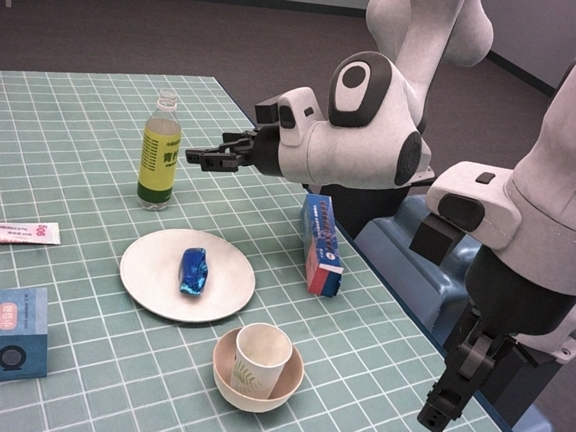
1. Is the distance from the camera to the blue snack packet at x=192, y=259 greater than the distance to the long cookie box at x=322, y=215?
no
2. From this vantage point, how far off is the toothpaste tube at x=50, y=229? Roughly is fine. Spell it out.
eighty-nine centimetres
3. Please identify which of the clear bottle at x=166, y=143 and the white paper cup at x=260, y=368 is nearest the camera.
the white paper cup
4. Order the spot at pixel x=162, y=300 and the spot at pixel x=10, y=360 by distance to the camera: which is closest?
the spot at pixel x=10, y=360
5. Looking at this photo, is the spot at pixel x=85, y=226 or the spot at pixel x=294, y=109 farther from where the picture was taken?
the spot at pixel x=85, y=226
